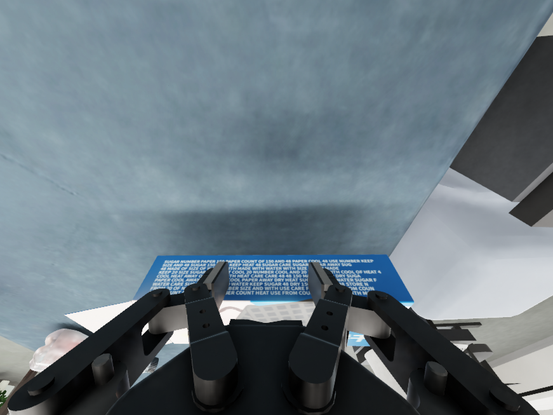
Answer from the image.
The depth at the spot at (451,86) is 159 mm.
The depth at the spot at (26,84) is 128 mm.
The depth at the spot at (144,13) is 118 mm.
The depth at the spot at (225,13) is 122 mm.
The depth at the spot at (46,102) is 135 mm.
